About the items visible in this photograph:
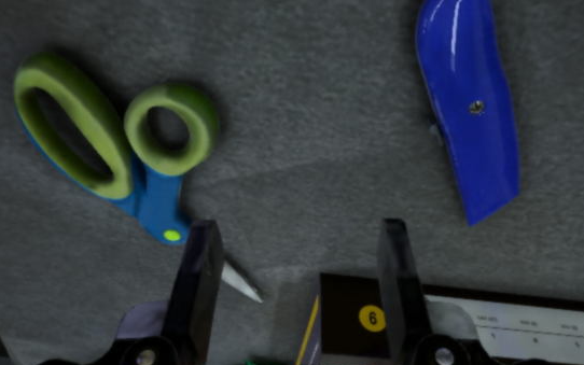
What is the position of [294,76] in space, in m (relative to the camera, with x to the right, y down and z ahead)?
(0.001, -0.047, 0.183)

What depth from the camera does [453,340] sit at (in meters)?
0.09

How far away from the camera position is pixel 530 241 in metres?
0.25

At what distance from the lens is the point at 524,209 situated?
0.753 ft

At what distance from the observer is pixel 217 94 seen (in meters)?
0.19

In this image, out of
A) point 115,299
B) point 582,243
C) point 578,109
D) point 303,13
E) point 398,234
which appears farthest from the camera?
point 115,299

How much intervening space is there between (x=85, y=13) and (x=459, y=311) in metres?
0.17

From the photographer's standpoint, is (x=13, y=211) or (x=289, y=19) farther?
(x=13, y=211)

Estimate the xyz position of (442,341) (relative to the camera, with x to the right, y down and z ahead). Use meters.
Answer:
(0.035, 0.037, 0.093)

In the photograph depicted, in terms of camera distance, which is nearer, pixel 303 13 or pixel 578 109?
pixel 303 13

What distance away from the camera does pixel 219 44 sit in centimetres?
17.5

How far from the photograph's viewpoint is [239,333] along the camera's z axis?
0.34m

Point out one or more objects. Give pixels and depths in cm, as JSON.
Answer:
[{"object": "blue utility knife", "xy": [446, 69], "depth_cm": 15.9}]

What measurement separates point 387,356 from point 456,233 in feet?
0.28

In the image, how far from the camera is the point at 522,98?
0.18 m

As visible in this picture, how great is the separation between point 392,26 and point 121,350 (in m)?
0.15

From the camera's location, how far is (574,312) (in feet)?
0.92

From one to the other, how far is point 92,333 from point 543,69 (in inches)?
14.75
